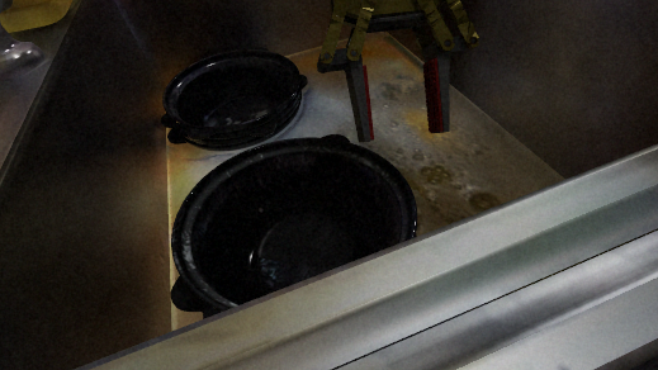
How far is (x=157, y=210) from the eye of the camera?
33.5 centimetres

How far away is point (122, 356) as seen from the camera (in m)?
0.096

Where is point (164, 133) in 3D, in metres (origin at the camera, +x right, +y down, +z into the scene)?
(-0.234, -0.073, 0.450)

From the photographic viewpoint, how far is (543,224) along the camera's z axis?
0.364 ft

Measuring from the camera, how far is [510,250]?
0.107 metres

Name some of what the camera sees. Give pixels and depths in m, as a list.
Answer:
- round black container (334, 232): 0.332 m

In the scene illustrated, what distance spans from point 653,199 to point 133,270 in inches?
11.82

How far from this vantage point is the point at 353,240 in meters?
0.324

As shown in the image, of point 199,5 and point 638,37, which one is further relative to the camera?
point 199,5

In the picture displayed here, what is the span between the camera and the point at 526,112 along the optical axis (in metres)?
0.360

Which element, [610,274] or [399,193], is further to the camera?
[399,193]

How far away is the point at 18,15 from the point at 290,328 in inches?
14.20

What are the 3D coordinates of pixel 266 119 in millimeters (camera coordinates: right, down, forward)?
(-81, -85, 413)

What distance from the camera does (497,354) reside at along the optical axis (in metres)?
0.088

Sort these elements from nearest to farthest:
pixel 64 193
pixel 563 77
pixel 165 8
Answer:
pixel 64 193
pixel 563 77
pixel 165 8

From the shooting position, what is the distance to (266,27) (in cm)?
52.5

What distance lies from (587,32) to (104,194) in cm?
40.8

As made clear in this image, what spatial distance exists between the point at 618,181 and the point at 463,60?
355 mm
